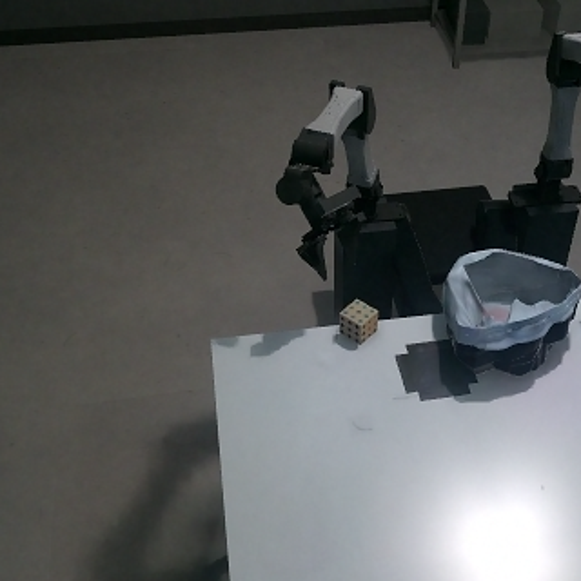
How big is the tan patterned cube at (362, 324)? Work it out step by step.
Real size ≈ 8.7 cm
Edge pixels: (341, 311), (375, 332)
Size in pixels = √((375 − 341)² + (332 − 311)²) = 40 px
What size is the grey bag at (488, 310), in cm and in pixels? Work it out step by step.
Real size ≈ 25.9 cm
Edge pixels: (443, 299), (567, 330)
Size in pixels = √((567 − 443)² + (330 − 299)²) = 128 px
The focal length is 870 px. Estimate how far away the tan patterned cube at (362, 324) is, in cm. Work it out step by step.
Distance = focal length × real size / size in pixels = 870 × 8.7 / 40 = 189.2 cm
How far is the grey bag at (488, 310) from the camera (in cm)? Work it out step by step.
Distance = focal length × real size / size in pixels = 870 × 25.9 / 128 = 176.0 cm
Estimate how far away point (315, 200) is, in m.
1.725
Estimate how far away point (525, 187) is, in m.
2.387
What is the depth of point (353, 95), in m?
1.847
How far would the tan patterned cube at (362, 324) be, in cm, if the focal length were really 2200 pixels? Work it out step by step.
Distance = focal length × real size / size in pixels = 2200 × 8.7 / 40 = 478.5 cm
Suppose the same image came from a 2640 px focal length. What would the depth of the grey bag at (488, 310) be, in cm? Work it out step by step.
Distance = focal length × real size / size in pixels = 2640 × 25.9 / 128 = 534.2 cm
